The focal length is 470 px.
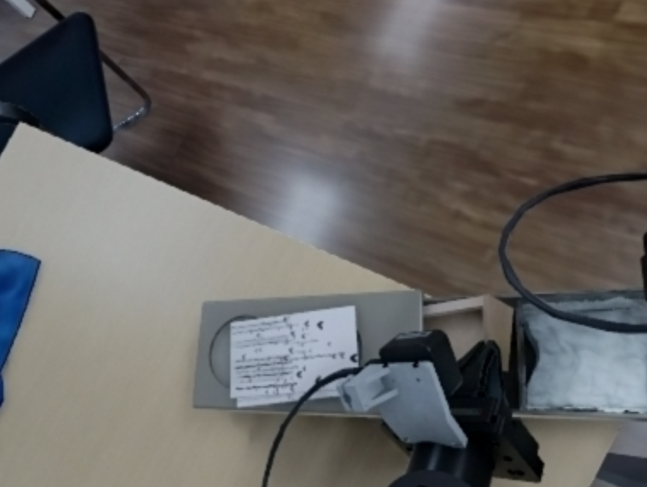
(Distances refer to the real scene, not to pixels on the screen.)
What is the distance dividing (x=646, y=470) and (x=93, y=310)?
0.808 m

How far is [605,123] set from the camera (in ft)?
4.258

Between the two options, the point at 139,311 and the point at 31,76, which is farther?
the point at 31,76

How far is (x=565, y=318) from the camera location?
0.810ft

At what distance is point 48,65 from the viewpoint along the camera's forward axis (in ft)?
4.913

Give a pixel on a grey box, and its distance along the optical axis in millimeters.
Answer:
(400, 311), 440 millimeters

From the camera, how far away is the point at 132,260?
673 mm

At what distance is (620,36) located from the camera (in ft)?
4.526

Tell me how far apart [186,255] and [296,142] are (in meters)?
1.045

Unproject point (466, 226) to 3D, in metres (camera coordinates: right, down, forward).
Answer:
(0.392, -0.024, 1.315)

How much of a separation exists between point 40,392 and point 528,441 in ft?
2.146

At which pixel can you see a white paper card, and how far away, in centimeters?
(277, 354), 45.7 centimeters

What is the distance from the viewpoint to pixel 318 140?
160.2 cm

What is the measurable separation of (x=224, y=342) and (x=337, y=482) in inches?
7.60

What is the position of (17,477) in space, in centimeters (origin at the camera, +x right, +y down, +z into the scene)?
(-42.8, 33.2, 60.0)

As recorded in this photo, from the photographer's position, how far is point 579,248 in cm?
119.1

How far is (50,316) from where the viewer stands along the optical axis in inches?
27.11
